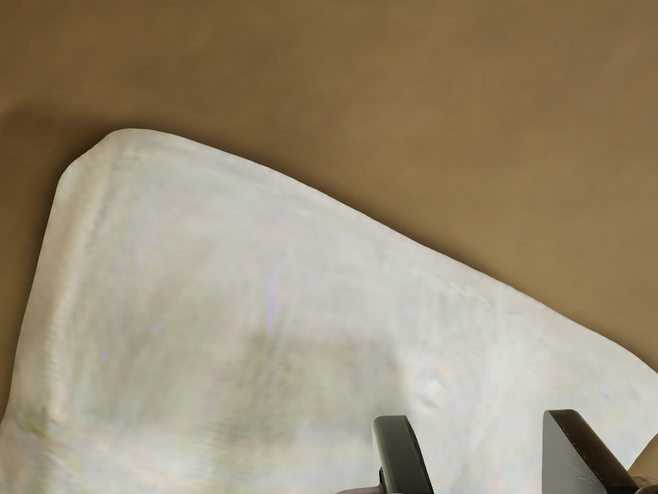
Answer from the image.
Quick one: depth of the spot at (266, 434)?
18.2 centimetres
Quick one: depth of the spot at (339, 469)?
18.2 centimetres
Quick one: depth of the spot at (365, 264)?
18.5 centimetres
Quick one: depth of the spot at (143, 386)?
17.6 centimetres
